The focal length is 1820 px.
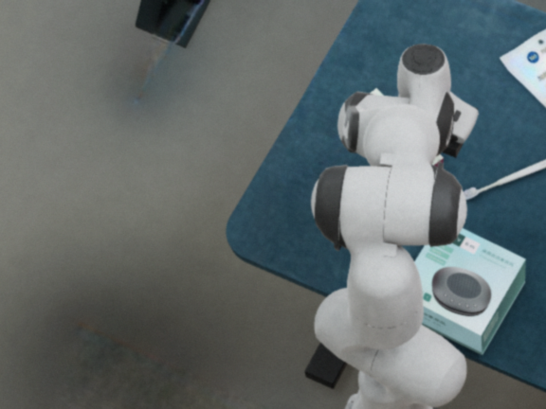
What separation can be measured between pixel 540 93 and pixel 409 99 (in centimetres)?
54.8

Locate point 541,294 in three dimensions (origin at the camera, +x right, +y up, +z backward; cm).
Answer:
(47.7, -16.1, -324.0)

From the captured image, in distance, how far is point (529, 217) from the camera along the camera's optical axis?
3315 mm

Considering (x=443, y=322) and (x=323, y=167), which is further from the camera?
(x=323, y=167)

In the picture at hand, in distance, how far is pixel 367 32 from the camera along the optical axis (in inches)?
139.25

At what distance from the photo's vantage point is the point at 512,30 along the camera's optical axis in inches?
138.15

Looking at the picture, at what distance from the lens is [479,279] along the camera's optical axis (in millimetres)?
3166

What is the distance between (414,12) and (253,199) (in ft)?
1.662

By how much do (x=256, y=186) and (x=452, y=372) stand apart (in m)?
0.755

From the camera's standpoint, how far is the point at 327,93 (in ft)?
11.416

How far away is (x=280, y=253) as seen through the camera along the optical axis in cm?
332.6

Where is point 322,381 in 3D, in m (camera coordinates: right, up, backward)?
(0.107, -0.381, -3.929)

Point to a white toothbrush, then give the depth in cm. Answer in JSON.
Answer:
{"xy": [542, 164], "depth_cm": 335.5}

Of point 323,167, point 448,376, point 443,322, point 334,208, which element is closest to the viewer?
point 334,208

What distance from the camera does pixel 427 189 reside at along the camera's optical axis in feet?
8.361

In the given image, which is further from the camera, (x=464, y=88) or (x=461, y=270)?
(x=464, y=88)

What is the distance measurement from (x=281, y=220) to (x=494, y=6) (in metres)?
0.613

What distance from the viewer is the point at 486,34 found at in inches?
138.20
